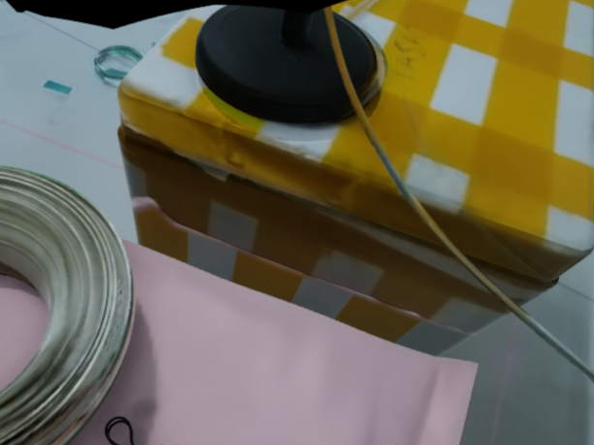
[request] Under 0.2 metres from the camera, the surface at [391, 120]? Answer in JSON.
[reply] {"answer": false}
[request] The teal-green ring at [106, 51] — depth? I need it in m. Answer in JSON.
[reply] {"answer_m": 0.780}
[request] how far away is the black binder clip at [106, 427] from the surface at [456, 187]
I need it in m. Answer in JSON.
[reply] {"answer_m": 0.213}
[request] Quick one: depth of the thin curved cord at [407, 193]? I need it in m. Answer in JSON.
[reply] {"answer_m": 0.181}
